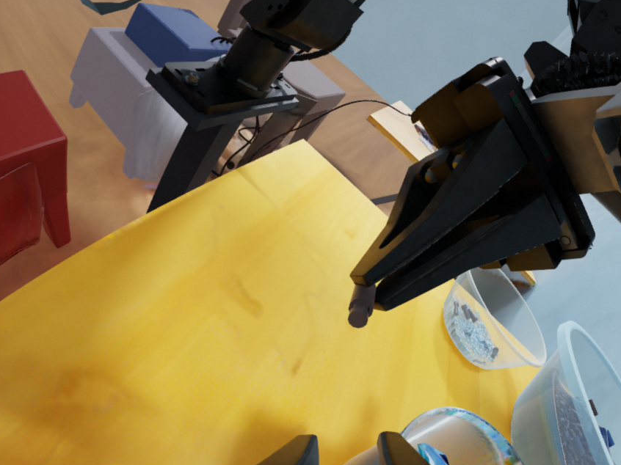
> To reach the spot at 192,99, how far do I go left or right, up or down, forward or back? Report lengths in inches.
5.5 to the left / 6.1 up / 7.6 forward
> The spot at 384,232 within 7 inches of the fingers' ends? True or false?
true
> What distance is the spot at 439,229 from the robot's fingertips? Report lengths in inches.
3.1
